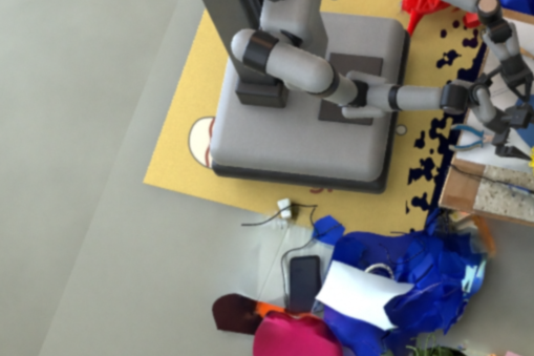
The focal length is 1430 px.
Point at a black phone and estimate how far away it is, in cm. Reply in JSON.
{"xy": [302, 271], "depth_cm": 387.7}
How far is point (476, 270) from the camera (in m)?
3.81
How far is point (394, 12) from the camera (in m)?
4.13
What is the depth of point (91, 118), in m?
4.11
